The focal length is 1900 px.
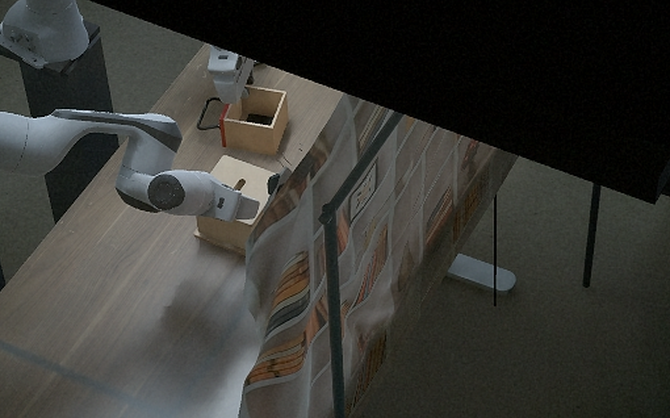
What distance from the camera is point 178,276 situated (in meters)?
3.982

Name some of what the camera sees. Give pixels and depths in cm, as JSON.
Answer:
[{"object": "red-fronted drawer", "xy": [233, 122], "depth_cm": 414.9}]

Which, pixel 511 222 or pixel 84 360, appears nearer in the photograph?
pixel 84 360

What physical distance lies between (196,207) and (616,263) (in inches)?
68.59

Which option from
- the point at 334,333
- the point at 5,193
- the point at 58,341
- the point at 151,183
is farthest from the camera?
the point at 5,193

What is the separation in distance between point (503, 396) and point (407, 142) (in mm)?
1395

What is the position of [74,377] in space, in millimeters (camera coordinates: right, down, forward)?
(-524, 339, 3820)

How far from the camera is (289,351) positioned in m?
3.318

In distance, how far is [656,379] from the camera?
15.846ft

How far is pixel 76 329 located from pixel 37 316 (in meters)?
0.092

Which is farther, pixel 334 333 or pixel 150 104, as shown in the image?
pixel 150 104

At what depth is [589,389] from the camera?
481.5 cm

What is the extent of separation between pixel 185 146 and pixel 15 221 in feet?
3.847

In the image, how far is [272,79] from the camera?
14.276 feet

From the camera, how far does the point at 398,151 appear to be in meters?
3.539

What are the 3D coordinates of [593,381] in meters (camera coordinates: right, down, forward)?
(0.656, 0.439, 4.831)

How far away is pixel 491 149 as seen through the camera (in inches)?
164.72

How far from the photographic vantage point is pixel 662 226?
203.05 inches
